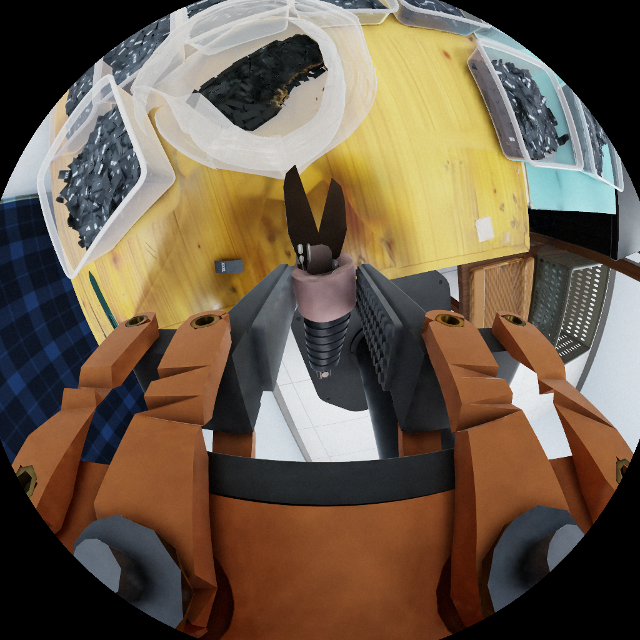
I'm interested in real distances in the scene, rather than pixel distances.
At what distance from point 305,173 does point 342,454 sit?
5.867ft

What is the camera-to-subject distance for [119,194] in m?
0.156

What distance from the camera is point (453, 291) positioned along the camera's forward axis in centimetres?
101.4

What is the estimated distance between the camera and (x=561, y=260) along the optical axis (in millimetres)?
385

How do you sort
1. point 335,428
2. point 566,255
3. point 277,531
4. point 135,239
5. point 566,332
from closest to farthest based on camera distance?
point 277,531 < point 135,239 < point 566,255 < point 566,332 < point 335,428

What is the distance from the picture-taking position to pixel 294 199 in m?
0.086

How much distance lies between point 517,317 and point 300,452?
163.7cm

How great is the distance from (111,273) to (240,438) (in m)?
0.334

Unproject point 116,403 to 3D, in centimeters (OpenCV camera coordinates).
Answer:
(-36.2, 14.9, 28.9)

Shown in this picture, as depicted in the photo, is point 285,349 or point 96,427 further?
point 285,349

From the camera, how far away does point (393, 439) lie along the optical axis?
339 millimetres

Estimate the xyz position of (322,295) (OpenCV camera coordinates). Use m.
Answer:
(0.001, -0.010, 0.096)

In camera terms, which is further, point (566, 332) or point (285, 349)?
point (285, 349)

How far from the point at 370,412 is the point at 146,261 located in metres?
0.469

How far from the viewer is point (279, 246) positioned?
0.224m

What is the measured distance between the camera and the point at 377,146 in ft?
0.587

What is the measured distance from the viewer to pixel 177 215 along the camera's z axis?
0.204 metres
